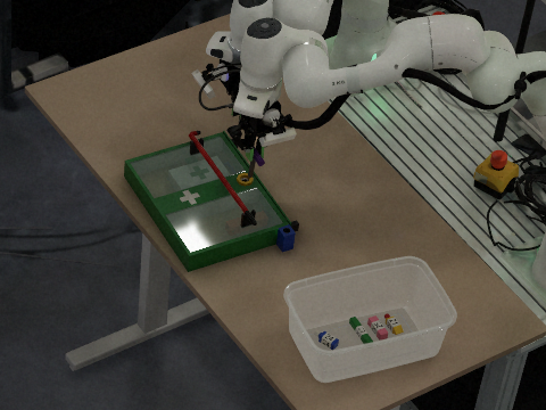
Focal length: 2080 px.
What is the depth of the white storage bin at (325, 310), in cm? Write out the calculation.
Actual size: about 33.4 cm
Edges: (292, 337), (449, 297)
Size in the image = sqrt((449 - 292)^2 + (337 - 297)^2) = 162 px
Distance = focal length * actual size / size in the image = 2080 * 33.4 / 162 = 428.8 cm
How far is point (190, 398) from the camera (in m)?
5.362
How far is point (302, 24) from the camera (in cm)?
444.6
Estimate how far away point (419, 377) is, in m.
4.294
